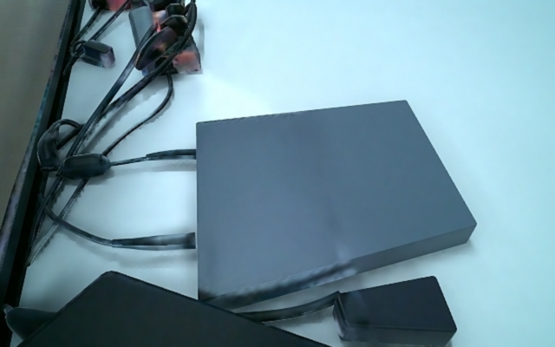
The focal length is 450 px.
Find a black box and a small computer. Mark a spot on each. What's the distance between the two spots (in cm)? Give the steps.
Black box: pixel (427, 314), depth ~ 23.6 cm
Small computer: pixel (398, 194), depth ~ 29.5 cm
Difference in the image plane ~ 6.0 cm
Depth difference = 29.5 - 23.6 = 5.9 cm
Straight-line distance = sqrt(difference in the image plane**2 + depth difference**2) = sqrt(6.0**2 + 5.9**2) = 8.4 cm
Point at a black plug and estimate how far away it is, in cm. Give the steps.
Location: (96, 51)
Edge pixels: (83, 49), (115, 59)
Size in pixels = sqrt((115 - 83)**2 + (59 - 49)**2) = 34 px
Real size ~ 3.0 cm
Distance = focal length * real size / size in pixels = 450 * 3.0 / 34 = 39.7 cm
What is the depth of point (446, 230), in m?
0.275
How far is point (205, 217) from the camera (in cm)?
27.5
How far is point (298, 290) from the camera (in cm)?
26.3
